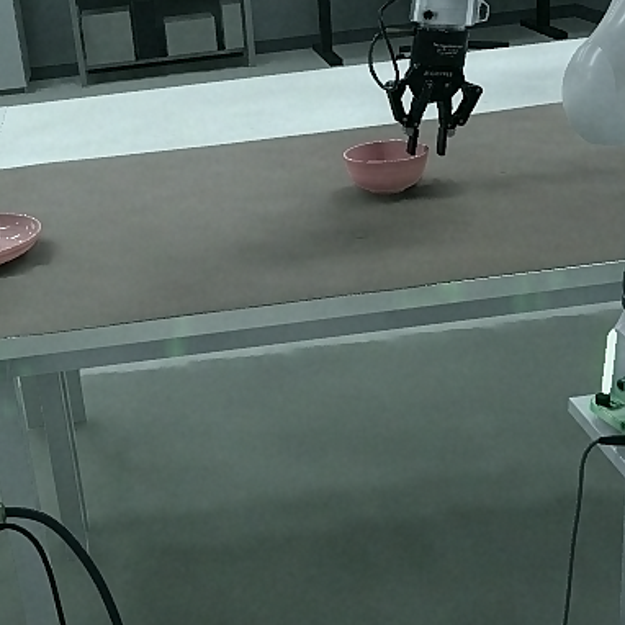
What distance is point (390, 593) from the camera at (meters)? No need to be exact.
~2.1 metres.
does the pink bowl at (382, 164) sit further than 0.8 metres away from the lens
Yes.
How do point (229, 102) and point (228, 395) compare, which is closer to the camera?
Point (229, 102).
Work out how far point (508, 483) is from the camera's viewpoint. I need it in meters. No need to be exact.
~2.4 metres.
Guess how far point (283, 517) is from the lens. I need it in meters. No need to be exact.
~2.3 metres.
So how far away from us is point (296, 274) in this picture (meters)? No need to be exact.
~1.4 metres.
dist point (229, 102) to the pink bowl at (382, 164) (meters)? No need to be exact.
~0.8 metres.
